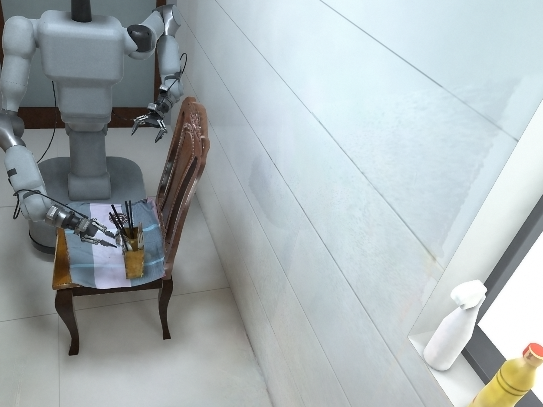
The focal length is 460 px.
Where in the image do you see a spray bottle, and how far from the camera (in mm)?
(459,323), 922 mm

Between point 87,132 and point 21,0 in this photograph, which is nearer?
point 87,132

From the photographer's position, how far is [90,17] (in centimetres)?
170.5

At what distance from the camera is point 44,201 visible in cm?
158.6

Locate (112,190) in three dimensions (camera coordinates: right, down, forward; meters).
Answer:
(-0.833, -0.067, 2.393)

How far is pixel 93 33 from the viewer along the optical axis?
1687 millimetres

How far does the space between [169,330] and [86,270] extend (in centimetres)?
51.3

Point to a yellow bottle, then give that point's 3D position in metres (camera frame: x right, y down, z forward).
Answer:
[508,390], at (0.417, 0.329, 0.812)

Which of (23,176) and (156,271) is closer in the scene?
(23,176)

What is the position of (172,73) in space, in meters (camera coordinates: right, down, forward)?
(-0.439, -0.579, 2.040)

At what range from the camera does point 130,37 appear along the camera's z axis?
1776 millimetres

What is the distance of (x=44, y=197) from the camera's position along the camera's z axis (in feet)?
5.24

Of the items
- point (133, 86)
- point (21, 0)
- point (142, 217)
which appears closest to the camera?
point (142, 217)

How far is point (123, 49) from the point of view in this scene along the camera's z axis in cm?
177.3

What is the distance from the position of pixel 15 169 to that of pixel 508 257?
5.093ft

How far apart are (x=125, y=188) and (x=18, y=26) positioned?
0.98m

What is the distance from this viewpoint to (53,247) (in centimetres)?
223.3

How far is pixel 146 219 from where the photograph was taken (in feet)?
6.63

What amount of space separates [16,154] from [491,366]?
1.61m
